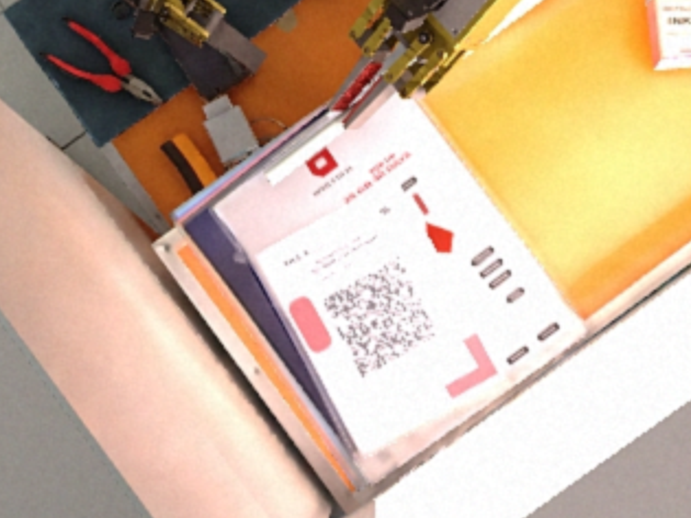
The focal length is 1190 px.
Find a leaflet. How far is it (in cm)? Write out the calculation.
Position in the image: (503, 301)
Edges: (291, 342), (493, 200)
Size in pixels = √((493 − 291)² + (342 − 200)²) = 247 px
Physical size ≈ 22.4 cm
Distance = focal length × physical size / size in pixels = 1190 × 22.4 / 247 = 107.9 cm
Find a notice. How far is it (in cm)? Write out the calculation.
Position in the image: (391, 308)
Edges: (326, 217), (435, 418)
Size in pixels = √((435 − 326)² + (418 − 217)²) = 229 px
Physical size ≈ 20.7 cm
Distance = focal length × physical size / size in pixels = 1190 × 20.7 / 229 = 107.6 cm
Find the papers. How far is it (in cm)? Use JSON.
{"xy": [334, 444], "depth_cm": 107.6}
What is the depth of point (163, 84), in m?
1.435
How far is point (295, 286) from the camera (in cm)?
108.8
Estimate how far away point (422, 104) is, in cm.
110.2
